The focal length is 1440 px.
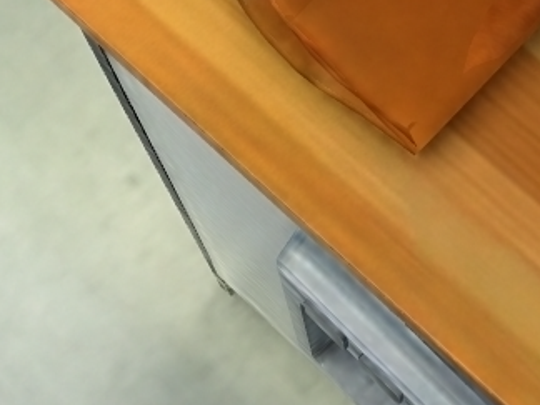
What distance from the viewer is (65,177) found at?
1019 mm

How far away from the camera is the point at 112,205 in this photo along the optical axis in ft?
3.314

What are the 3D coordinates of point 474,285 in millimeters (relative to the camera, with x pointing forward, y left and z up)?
(387, -54, -22)

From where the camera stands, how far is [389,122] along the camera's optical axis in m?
0.394

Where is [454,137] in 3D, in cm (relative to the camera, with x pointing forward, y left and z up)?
(39.9, -5.0, 1.8)

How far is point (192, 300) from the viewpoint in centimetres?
98.6

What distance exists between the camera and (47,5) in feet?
3.467

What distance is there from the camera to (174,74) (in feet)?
1.348

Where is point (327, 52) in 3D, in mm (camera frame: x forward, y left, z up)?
(398, -16, 41)

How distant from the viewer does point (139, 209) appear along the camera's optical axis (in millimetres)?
1008

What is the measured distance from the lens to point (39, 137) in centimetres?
102.9

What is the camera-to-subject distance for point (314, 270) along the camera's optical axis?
504mm
